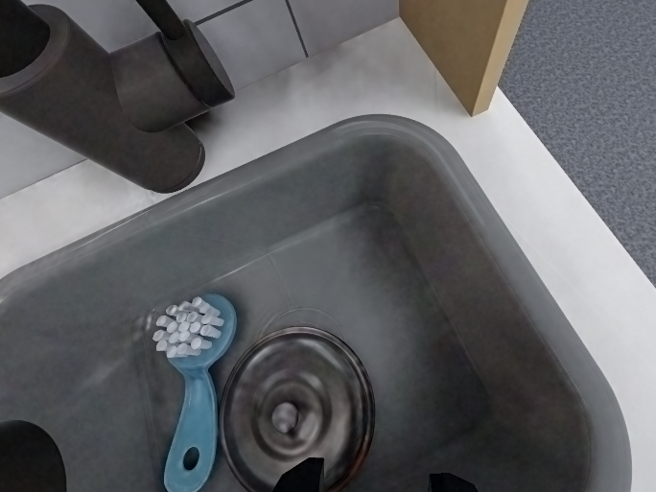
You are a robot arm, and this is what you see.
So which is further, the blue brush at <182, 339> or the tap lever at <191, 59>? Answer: The blue brush.
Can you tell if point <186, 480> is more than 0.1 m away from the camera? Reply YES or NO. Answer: YES.
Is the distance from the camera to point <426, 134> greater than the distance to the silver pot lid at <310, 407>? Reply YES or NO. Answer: NO.
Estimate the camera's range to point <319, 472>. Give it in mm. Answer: 88 mm.
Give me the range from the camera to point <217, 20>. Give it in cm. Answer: 13.4 cm.
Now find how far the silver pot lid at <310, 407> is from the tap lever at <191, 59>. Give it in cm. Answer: 16.6 cm.
